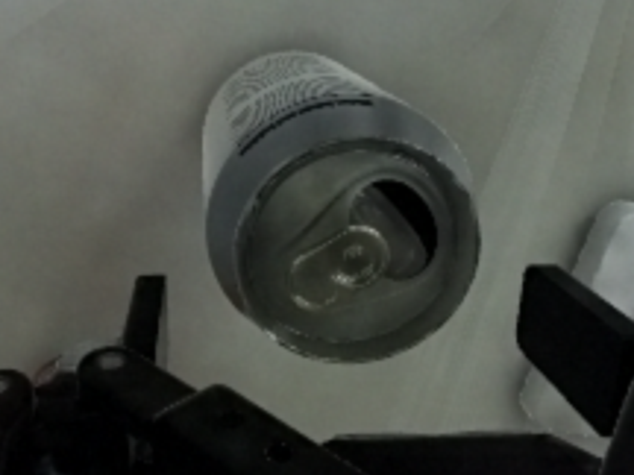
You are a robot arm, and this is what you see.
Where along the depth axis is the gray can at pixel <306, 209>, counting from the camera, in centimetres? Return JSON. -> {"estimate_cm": 14.5}
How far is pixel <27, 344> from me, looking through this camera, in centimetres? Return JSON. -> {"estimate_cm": 27.3}
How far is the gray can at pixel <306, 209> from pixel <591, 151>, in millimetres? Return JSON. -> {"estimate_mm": 180}
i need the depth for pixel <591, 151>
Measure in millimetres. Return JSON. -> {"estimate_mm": 286}
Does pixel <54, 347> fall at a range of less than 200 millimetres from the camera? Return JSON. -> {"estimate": false}
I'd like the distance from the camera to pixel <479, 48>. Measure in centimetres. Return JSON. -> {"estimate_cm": 26.2}
